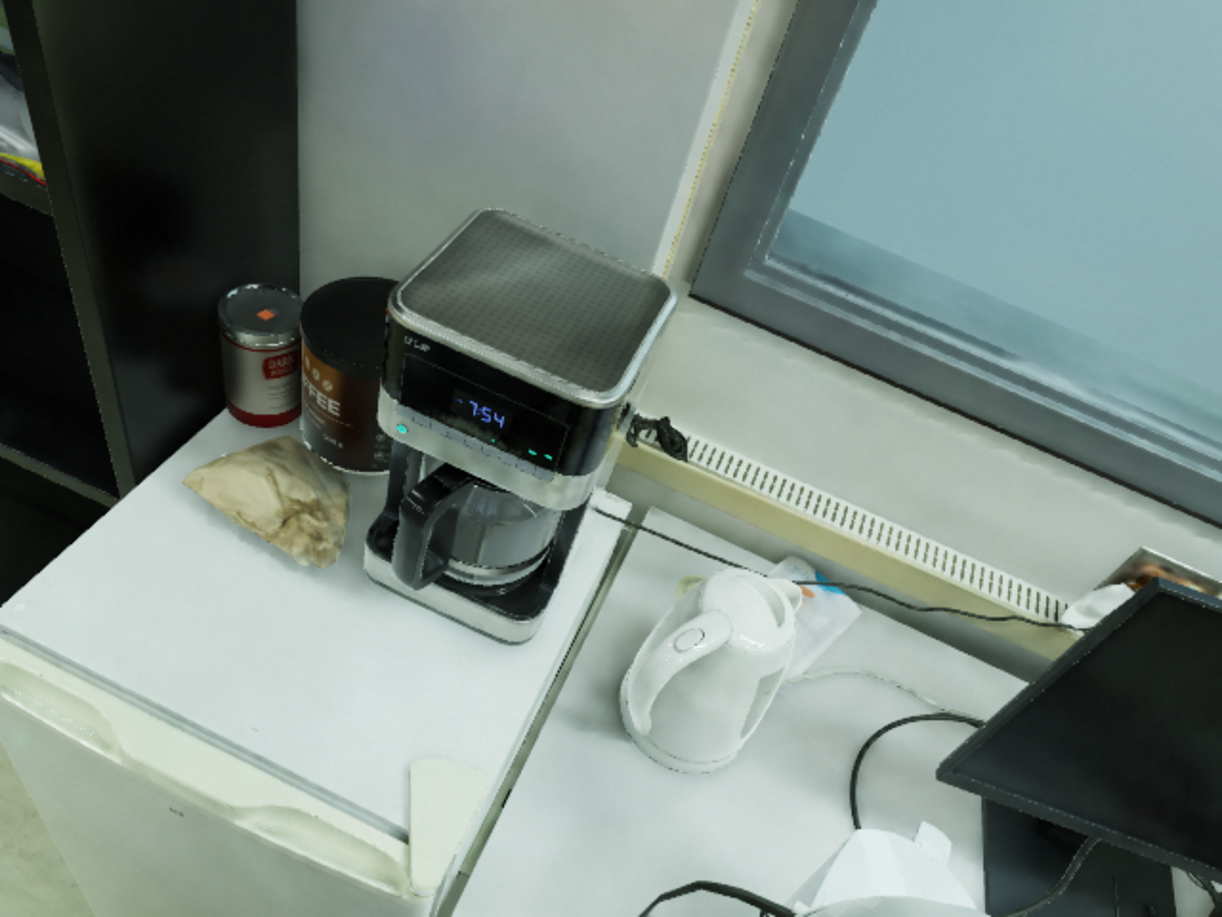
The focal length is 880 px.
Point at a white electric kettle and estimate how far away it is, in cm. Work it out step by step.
Location: (724, 696)
Edge pixels: (653, 629), (777, 691)
Size in pixels = sqrt((777 - 653)^2 + (691 - 629)^2) = 139 px
Real size ≈ 14.8 cm
Distance from the camera = focal length * real size / size in pixels = 880 * 14.8 / 139 = 93.7 cm
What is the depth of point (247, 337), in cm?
93.3
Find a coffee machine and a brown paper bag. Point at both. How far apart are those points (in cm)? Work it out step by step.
Coffee machine: pixel (533, 413), depth ≈ 69.2 cm
Brown paper bag: pixel (283, 501), depth ≈ 90.6 cm
Offset in the image plane ≈ 28.8 cm
Depth offset = 90.6 - 69.2 = 21.4 cm
Total distance = sqrt(offset in the image plane^2 + depth offset^2) = sqrt(28.8^2 + 21.4^2) = 35.9 cm
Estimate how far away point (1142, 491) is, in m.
1.010
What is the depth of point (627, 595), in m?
1.165
